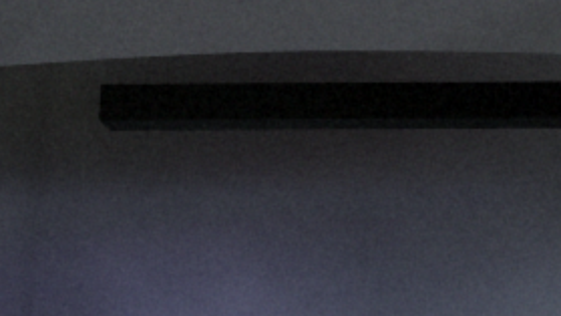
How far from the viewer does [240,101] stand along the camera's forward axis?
59.6 centimetres

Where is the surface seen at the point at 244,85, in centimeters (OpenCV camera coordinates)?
(-2.9, -5.8, 59.9)

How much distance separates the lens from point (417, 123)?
59.6cm

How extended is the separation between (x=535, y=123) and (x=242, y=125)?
0.238 m

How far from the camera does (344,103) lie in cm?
58.9

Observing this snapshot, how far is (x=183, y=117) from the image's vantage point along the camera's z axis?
597 millimetres

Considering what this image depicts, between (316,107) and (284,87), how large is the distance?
0.031 metres

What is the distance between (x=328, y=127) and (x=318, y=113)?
2.7cm

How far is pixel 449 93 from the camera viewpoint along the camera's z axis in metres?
0.585

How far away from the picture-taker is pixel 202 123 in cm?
60.7

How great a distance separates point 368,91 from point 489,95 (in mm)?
96

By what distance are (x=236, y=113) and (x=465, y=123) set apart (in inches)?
7.26

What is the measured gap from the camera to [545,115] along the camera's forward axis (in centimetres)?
57.4

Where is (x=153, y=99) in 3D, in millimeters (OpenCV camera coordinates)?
(-101, -46, 602)

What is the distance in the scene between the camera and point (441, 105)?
58.3 centimetres

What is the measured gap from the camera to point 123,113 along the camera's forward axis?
0.601m

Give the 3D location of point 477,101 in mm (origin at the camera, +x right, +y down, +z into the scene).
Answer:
(156, -45, 581)

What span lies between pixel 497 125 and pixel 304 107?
15.9 centimetres
